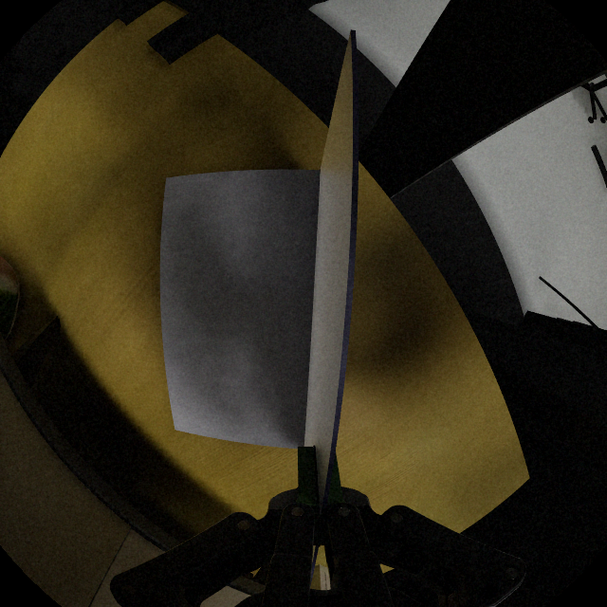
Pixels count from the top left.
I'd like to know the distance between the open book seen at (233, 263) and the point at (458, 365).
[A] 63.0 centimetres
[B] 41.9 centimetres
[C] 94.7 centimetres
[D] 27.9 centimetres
D
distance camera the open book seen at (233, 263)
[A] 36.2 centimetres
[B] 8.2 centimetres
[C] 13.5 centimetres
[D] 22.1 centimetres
D
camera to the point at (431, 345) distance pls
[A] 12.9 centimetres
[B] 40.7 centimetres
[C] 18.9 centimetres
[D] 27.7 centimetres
D
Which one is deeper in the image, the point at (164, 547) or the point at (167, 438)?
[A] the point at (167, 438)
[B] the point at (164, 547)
A
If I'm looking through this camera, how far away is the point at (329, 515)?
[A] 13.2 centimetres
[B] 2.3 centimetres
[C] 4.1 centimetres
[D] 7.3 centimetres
D
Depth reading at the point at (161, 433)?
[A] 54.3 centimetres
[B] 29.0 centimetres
B
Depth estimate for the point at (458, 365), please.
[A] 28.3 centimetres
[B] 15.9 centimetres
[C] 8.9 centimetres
A
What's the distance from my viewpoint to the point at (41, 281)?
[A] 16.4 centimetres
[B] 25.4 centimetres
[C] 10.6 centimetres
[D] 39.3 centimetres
B
